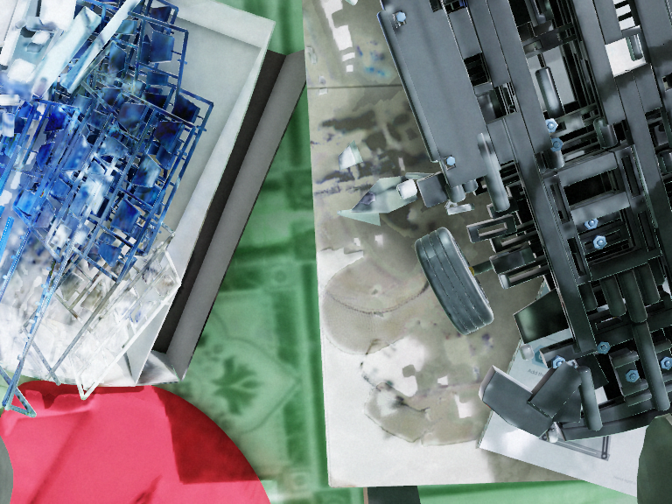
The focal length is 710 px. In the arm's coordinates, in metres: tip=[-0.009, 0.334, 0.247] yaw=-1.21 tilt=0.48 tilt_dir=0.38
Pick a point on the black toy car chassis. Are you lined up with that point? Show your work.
Black toy car chassis: pixel (554, 178)
Going straight down, the gripper lands at: (334, 199)
Gap right in the picture ≈ 0.096 m
Gap up in the picture ≈ 0.019 m
Picture right, in the arm's axes = (cos(yaw), sin(yaw)) = (cos(-1.21), sin(-1.21)) = (0.353, -0.936)
Picture up, in the arm's axes = (-sin(yaw), cos(yaw)) = (0.936, 0.353)
Move = gap right × picture right + gap up × picture up = 0.096 × (0.353, -0.936) + 0.019 × (0.936, 0.353) = (0.052, -0.083) m
Goal = tip + move = (-0.009, 0.334) + (0.052, -0.083) = (0.043, 0.251) m
Length of the move = √(0.052² + (-0.083)²) = 0.098 m
Lined up (within 0.02 m)? 0.098 ≥ 0.02, so no
